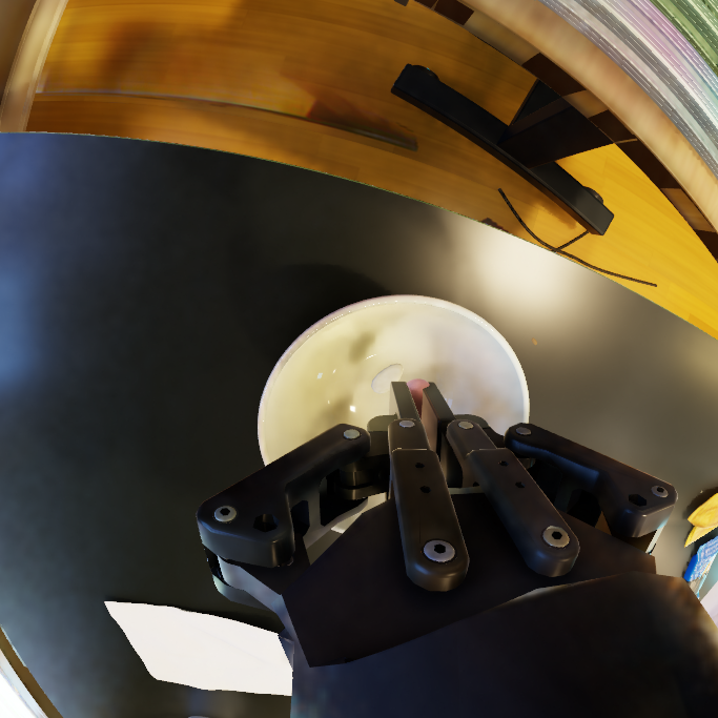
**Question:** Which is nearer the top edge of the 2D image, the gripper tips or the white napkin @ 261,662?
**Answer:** the gripper tips

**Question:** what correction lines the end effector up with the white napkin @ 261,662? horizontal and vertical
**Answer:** 4.5 inches left; 12.2 inches down

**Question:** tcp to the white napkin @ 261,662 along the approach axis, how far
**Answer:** 2.0 inches

